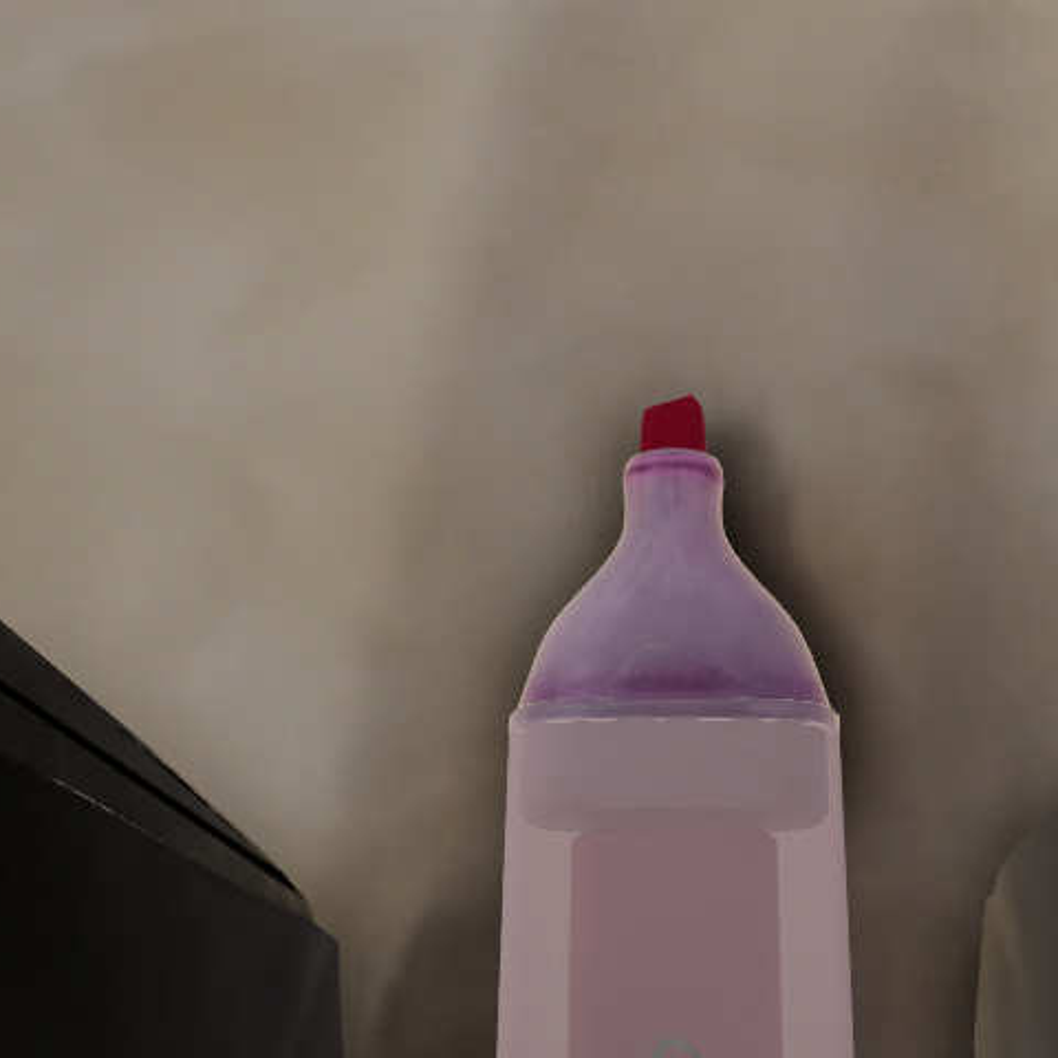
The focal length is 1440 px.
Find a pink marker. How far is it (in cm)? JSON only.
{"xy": [629, 898], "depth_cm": 9.3}
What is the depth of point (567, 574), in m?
0.116
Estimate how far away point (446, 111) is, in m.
0.130
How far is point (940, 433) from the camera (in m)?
0.120
